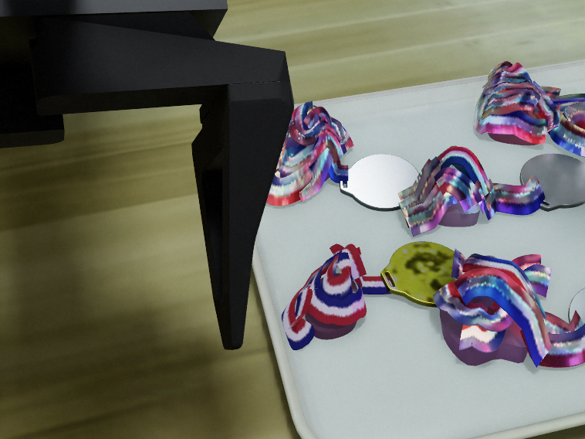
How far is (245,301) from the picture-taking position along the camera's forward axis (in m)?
0.251

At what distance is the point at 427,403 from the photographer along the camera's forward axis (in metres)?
0.360

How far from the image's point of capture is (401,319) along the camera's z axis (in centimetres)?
39.1

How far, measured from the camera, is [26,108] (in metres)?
0.264

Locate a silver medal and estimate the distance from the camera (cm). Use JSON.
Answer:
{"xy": [444, 191], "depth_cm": 42.3}

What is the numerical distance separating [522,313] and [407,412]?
6.6cm

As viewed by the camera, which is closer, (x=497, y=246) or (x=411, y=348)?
(x=411, y=348)

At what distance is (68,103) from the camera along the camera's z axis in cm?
23.3

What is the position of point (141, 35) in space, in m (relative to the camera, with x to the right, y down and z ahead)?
(-0.042, -0.051, 0.234)

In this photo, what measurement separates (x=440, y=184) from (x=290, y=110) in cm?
19.7

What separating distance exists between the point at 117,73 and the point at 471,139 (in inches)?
11.39

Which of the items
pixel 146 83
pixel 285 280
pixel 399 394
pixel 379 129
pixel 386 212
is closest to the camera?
pixel 146 83

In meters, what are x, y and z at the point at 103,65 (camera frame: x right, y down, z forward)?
(-0.052, -0.042, 0.229)

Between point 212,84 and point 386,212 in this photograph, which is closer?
point 212,84

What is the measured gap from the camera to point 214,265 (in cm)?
27.0

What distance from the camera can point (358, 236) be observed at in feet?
1.401

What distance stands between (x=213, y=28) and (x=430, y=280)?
19.2 centimetres

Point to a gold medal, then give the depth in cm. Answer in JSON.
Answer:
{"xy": [424, 277], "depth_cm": 40.2}

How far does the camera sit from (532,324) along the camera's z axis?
36.5 cm
